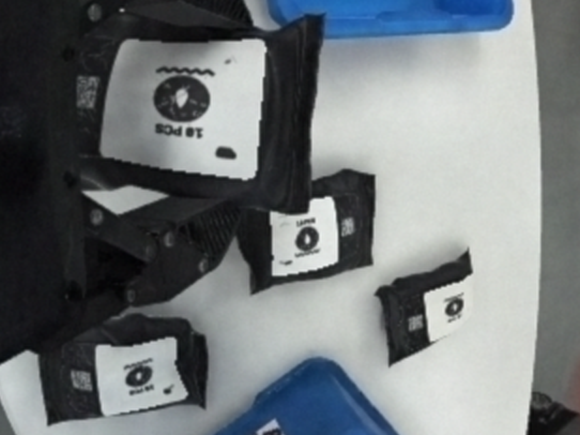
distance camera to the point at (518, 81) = 17 inches.
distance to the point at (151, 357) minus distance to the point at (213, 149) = 5 inches.
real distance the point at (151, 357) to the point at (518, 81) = 19 inches.
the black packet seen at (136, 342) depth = 11 inches.
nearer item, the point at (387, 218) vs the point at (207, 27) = The point at (207, 27).
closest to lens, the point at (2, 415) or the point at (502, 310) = The point at (502, 310).
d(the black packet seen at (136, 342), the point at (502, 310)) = 16 inches.
